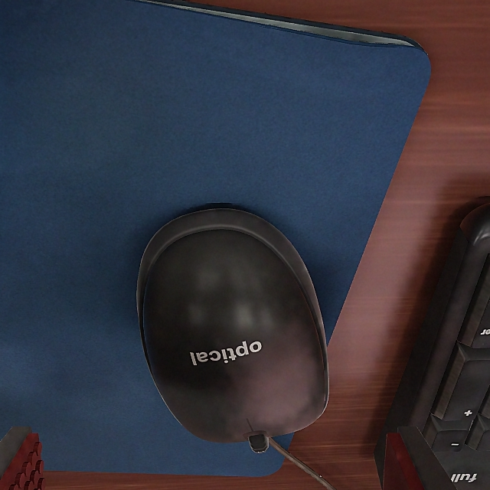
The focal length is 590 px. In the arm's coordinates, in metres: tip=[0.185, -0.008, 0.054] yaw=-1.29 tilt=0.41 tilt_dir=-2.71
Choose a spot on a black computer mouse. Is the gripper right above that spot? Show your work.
Black computer mouse: pixel (239, 274)
Spot straight below the gripper: (215, 371)
Gap right in the picture ≈ 0.009 m
Gap up in the picture ≈ 0.028 m
Picture right, in the arm's axes = (cos(yaw), sin(yaw)) = (cos(-1.29), sin(-1.29)) = (0.277, -0.961)
Picture up, in the arm's axes = (-sin(yaw), cos(yaw)) = (0.961, 0.277)
Move = gap right × picture right + gap up × picture up = 0.009 × (0.277, -0.961) + 0.028 × (0.961, 0.277) = (0.029, -0.001) m
New position = tip + move = (0.185, -0.008) + (0.029, -0.001) = (0.214, -0.009) m
Length of the move = √(0.029² + (-0.001)²) = 0.029 m
Lined up (within 0.02 m)? 0.029 ≥ 0.02, so no
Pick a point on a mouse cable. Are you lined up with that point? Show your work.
Mouse cable: pixel (302, 464)
Spot straight below the gripper: (215, 371)
Gap right in the picture ≈ 0.038 m
Gap up in the picture ≈ -0.104 m
Picture right, in the arm's axes = (cos(yaw), sin(yaw)) = (cos(-1.29), sin(-1.29)) = (0.277, -0.961)
Picture up, in the arm's axes = (-sin(yaw), cos(yaw)) = (0.961, 0.277)
Move = gap right × picture right + gap up × picture up = 0.038 × (0.277, -0.961) + (-0.104) × (0.961, 0.277) = (-0.089, -0.065) m
New position = tip + move = (0.185, -0.008) + (-0.089, -0.065) = (0.096, -0.073) m
Length of the move = √((-0.089)² + (-0.065)²) = 0.110 m
Lined up (within 0.02 m)? 0.110 ≥ 0.02, so no
